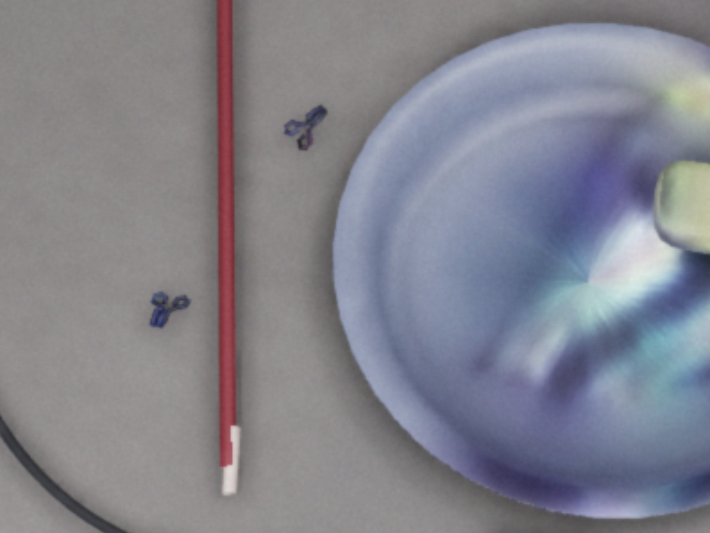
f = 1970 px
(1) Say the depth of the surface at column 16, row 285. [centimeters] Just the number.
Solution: 64
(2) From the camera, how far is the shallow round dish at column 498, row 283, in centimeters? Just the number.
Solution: 61
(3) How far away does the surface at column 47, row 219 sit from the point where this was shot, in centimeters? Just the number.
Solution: 65
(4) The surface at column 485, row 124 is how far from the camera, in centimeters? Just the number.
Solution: 63
